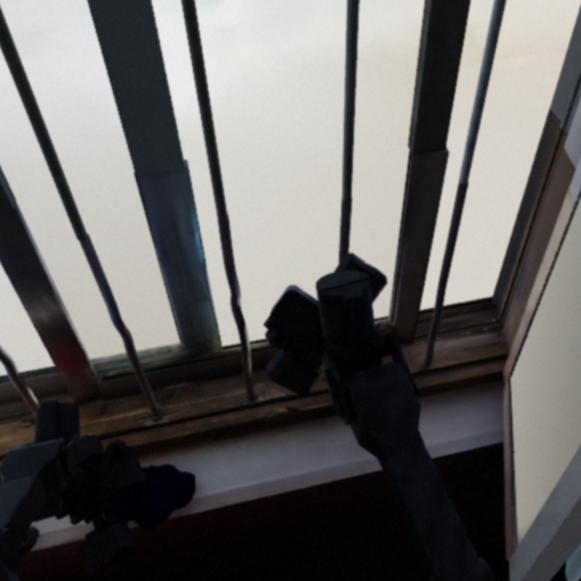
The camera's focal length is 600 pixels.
Query: What depth would a depth sensor at the camera report for the spot at pixel column 96, row 509?
1: 36.8 cm
2: 23.8 cm
3: 57.0 cm
4: 88.3 cm
Result: 4
Query: What depth would a depth sensor at the camera report for the spot at pixel column 477, row 564?
1: 178.6 cm
2: 49.7 cm
3: 94.2 cm
4: 338.4 cm
Result: 2
Query: What depth would a depth sensor at the camera report for the spot at pixel column 10, row 198?
1: 77.6 cm
2: 40.1 cm
Result: 1
Query: What depth would a depth sensor at the camera report for the spot at pixel column 19, row 551?
1: 62.1 cm
2: 94.5 cm
Result: 2
Query: What depth would a depth sensor at the camera report for the spot at pixel column 454, row 47?
1: 71.4 cm
2: 16.2 cm
3: 7.7 cm
4: 34.0 cm
Result: 1
